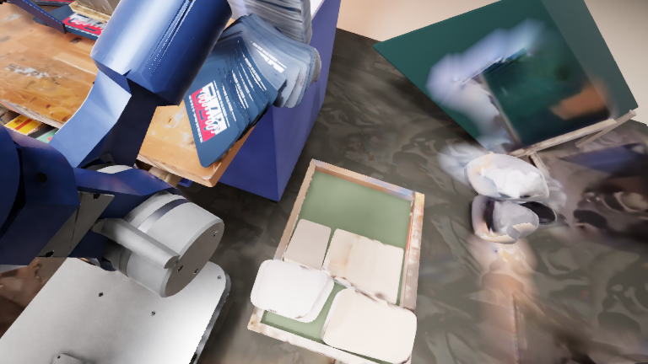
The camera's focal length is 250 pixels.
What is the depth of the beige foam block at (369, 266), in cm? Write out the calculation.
Actual size ≈ 20.1 cm
Edges: (327, 252), (399, 276)
Apparent size = sqrt((399 - 327)^2 + (276 - 252)^2) = 76 px
Depth = focal length * actual size / apparent size = 250 * 20.1 / 76 = 66.1 cm
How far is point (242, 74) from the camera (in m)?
0.479
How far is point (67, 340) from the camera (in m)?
0.715
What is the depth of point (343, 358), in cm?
56.1
